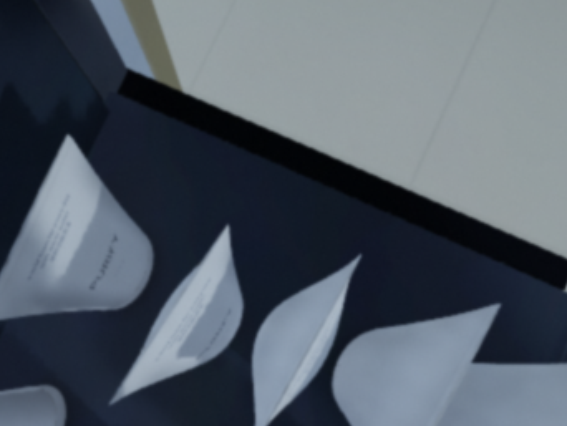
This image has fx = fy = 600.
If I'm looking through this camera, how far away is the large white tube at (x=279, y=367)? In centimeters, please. 23.1cm
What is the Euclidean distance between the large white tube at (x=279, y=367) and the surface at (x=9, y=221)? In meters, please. 0.185m
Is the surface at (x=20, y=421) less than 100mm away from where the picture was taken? no
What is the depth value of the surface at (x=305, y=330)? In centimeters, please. 22.8cm
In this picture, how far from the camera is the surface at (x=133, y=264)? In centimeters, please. 32.3cm
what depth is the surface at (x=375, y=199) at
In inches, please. 16.0in
